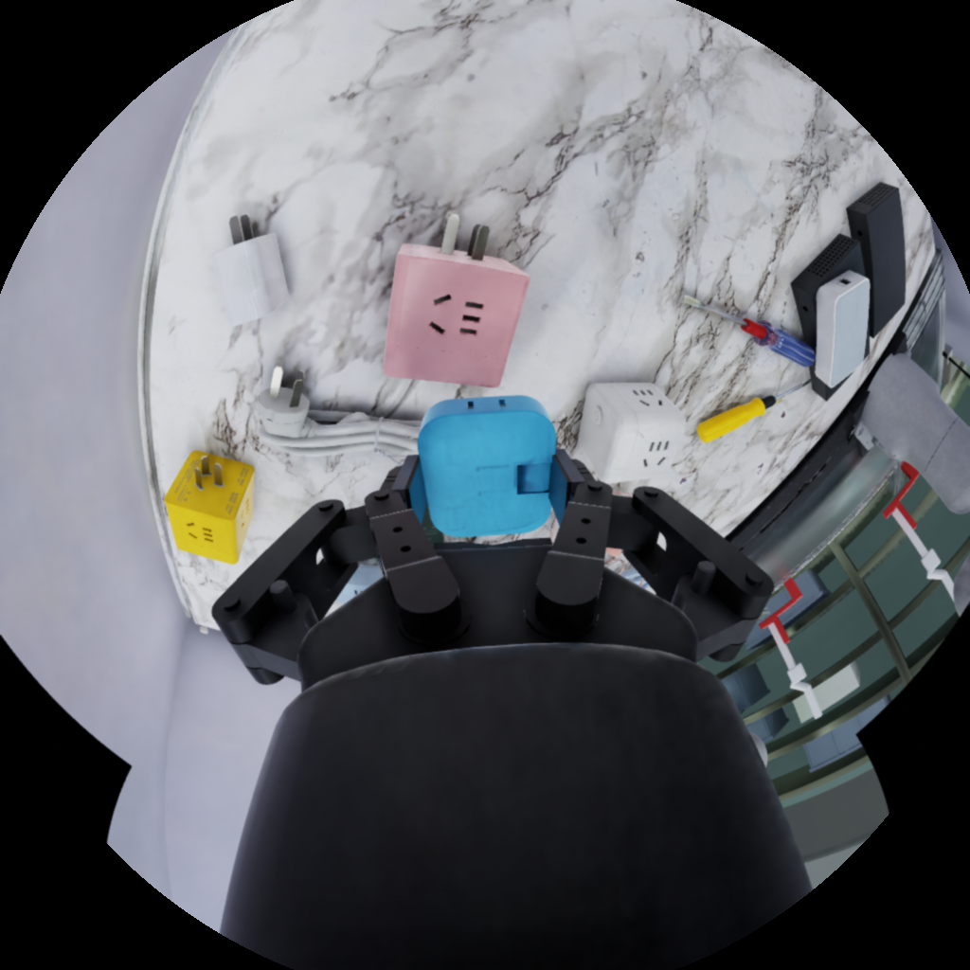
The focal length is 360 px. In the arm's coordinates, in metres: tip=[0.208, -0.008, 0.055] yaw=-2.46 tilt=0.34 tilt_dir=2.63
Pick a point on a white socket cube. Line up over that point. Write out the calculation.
White socket cube: pixel (614, 427)
Going straight down, the gripper lands at: (482, 458)
Offset right in the picture ≈ 0.091 m
Offset up in the picture ≈ -0.020 m, ignoring height (the point only appears above the landing spot because of the viewpoint)
Picture right, in the arm's axes = (cos(yaw), sin(yaw)) = (cos(-2.46), sin(-2.46)) = (-0.777, -0.630)
Picture up, in the arm's axes = (-sin(yaw), cos(yaw)) = (0.630, -0.777)
Move = offset right × picture right + offset up × picture up = 0.091 × (-0.777, -0.630) + (-0.020) × (0.630, -0.777) = (-0.083, -0.042) m
Goal = tip + move = (0.208, -0.008) + (-0.083, -0.042) = (0.125, -0.050) m
Distance to move = √((-0.083)² + (-0.042)²) = 0.093 m
Lined up to begin with (within 0.02 m)? 0.093 ≥ 0.02, so no
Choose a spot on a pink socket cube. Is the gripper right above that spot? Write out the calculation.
Pink socket cube: pixel (440, 328)
Going straight down, the gripper lands at: (482, 458)
Offset right in the picture ≈ -0.012 m
Offset up in the picture ≈ 0.052 m
Picture right, in the arm's axes = (cos(yaw), sin(yaw)) = (cos(-2.46), sin(-2.46)) = (-0.777, -0.630)
Picture up, in the arm's axes = (-sin(yaw), cos(yaw)) = (0.630, -0.777)
Move = offset right × picture right + offset up × picture up = -0.012 × (-0.777, -0.630) + 0.052 × (0.630, -0.777) = (0.042, -0.033) m
Goal = tip + move = (0.208, -0.008) + (0.042, -0.033) = (0.250, -0.041) m
Distance to move = √(0.042² + (-0.033)²) = 0.053 m
Lined up (within 0.02 m)? 0.053 ≥ 0.02, so no
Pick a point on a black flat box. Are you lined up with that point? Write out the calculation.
Black flat box: pixel (800, 286)
Going straight down, the gripper lands at: (482, 458)
Offset right in the picture ≈ 0.289 m
Offset up in the picture ≈ 0.091 m
Picture right, in the arm's axes = (cos(yaw), sin(yaw)) = (cos(-2.46), sin(-2.46)) = (-0.777, -0.630)
Picture up, in the arm's axes = (-sin(yaw), cos(yaw)) = (0.630, -0.777)
Move = offset right × picture right + offset up × picture up = 0.289 × (-0.777, -0.630) + 0.091 × (0.630, -0.777) = (-0.167, -0.253) m
Goal = tip + move = (0.208, -0.008) + (-0.167, -0.253) = (0.041, -0.261) m
Distance to move = √((-0.167)² + (-0.253)²) = 0.303 m
Lined up (within 0.02 m)? 0.303 ≥ 0.02, so no
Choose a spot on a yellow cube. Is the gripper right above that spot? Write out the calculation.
Yellow cube: pixel (226, 488)
Going straight down, the gripper lands at: (482, 458)
Offset right in the picture ≈ -0.183 m
Offset up in the picture ≈ -0.043 m
Picture right, in the arm's axes = (cos(yaw), sin(yaw)) = (cos(-2.46), sin(-2.46)) = (-0.777, -0.630)
Picture up, in the arm's axes = (-sin(yaw), cos(yaw)) = (0.630, -0.777)
Move = offset right × picture right + offset up × picture up = -0.183 × (-0.777, -0.630) + (-0.043) × (0.630, -0.777) = (0.115, 0.149) m
Goal = tip + move = (0.208, -0.008) + (0.115, 0.149) = (0.323, 0.141) m
Distance to move = √(0.115² + 0.149²) = 0.188 m
Lined up (within 0.02 m)? 0.188 ≥ 0.02, so no
